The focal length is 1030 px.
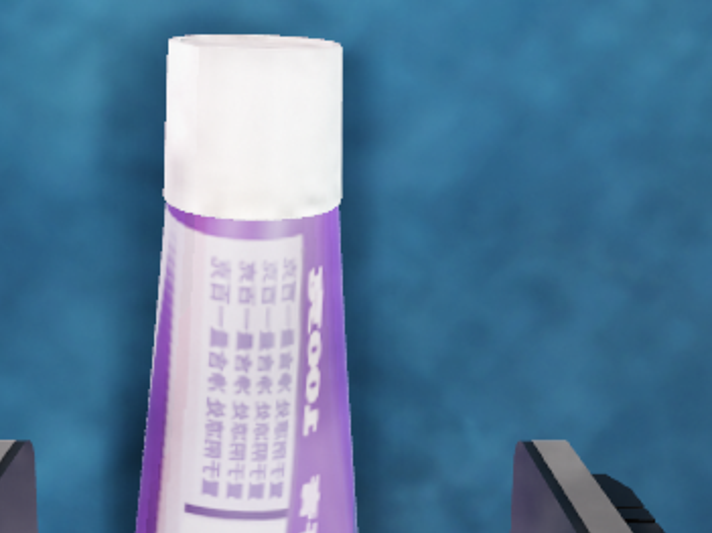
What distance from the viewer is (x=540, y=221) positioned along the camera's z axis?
0.700 feet

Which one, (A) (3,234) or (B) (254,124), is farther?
(A) (3,234)

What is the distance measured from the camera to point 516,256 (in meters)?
0.214

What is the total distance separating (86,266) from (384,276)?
0.061 metres

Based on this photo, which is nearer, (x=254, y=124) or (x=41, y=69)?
(x=254, y=124)

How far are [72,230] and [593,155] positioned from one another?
10.7 centimetres

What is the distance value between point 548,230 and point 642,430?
4.9 cm

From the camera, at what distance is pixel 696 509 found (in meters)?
0.229

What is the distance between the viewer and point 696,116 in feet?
0.690

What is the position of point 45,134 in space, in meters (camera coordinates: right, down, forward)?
(-0.062, -0.026, 0.204)

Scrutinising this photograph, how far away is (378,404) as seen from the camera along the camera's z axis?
0.721 ft

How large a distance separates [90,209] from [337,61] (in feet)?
0.206

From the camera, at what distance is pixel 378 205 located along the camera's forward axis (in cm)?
21.1

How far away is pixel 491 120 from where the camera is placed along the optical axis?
20.8 cm

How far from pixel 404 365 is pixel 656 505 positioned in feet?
0.209

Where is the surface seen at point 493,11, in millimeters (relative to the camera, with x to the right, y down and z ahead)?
(27, -51, 204)

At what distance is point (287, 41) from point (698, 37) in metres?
0.082

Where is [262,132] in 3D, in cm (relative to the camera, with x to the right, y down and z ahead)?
(-1.6, -2.2, 17.2)

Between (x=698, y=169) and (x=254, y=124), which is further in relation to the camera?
(x=698, y=169)

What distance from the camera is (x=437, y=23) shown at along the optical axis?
20.4 cm

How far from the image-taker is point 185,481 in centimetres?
19.5
